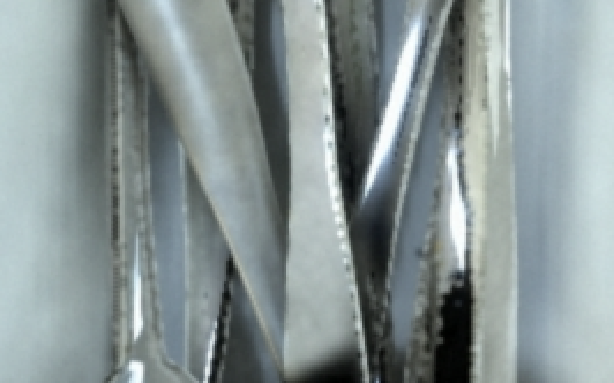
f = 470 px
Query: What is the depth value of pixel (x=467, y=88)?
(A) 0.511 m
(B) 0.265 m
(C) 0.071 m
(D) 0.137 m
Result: C
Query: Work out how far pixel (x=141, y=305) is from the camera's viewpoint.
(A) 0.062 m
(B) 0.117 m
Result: A
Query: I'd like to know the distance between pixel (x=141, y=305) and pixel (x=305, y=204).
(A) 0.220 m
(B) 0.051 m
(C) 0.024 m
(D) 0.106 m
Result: C
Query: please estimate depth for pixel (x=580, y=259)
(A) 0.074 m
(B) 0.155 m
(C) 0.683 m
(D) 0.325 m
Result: A
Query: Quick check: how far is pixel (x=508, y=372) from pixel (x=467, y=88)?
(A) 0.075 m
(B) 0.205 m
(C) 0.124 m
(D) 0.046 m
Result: D
